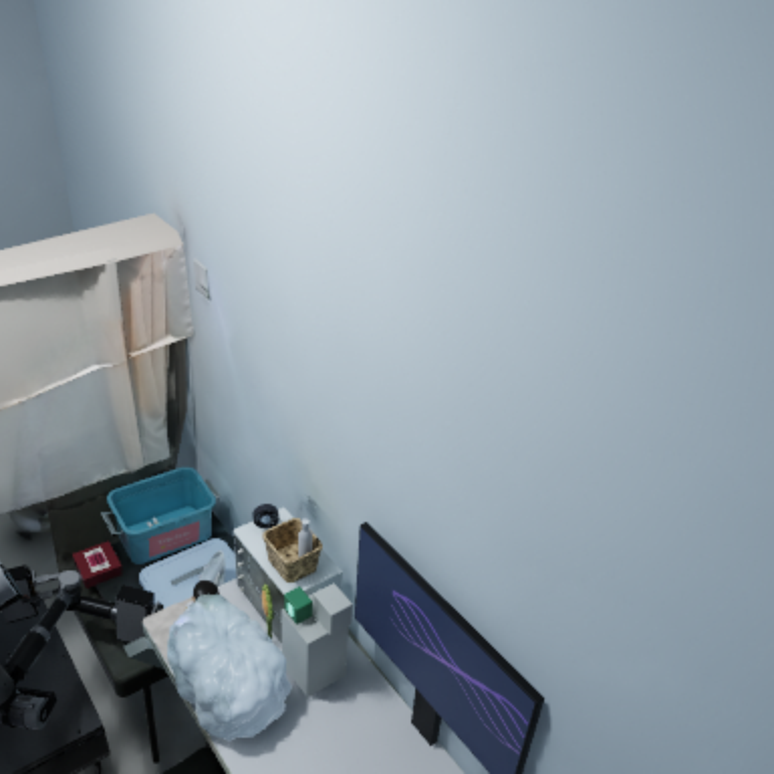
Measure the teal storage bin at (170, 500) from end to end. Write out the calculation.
Actual size ≈ 31.2 cm
Opposite edges: (110, 532), (219, 496)
Apparent size = sqrt((219 - 110)^2 + (532 - 496)^2) = 115 px
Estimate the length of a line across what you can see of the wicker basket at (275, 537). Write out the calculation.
Actual size ≈ 12.4 cm
Opposite edges: (281, 524), (307, 576)
Apparent size = sqrt((307 - 281)^2 + (576 - 524)^2) = 58 px
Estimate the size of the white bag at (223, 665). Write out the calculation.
Actual size ≈ 27.5 cm
Opposite edges: (183, 614), (268, 723)
Apparent size = sqrt((268 - 183)^2 + (723 - 614)^2) = 138 px
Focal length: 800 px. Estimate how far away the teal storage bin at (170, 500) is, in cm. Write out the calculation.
Depth = focal length * actual size / apparent size = 800 * 31.2 / 115 = 217.0 cm
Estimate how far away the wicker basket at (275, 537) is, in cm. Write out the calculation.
Depth = focal length * actual size / apparent size = 800 * 12.4 / 58 = 171.0 cm
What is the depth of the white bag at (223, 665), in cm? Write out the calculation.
Depth = focal length * actual size / apparent size = 800 * 27.5 / 138 = 159.4 cm
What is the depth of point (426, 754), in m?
1.56
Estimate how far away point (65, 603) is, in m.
1.93
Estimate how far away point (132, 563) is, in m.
2.23
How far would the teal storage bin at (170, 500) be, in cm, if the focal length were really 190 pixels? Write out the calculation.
Depth = focal length * actual size / apparent size = 190 * 31.2 / 115 = 51.5 cm
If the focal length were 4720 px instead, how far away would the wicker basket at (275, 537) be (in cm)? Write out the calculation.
Depth = focal length * actual size / apparent size = 4720 * 12.4 / 58 = 1009.1 cm
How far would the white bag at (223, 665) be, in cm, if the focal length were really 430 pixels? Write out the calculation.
Depth = focal length * actual size / apparent size = 430 * 27.5 / 138 = 85.7 cm
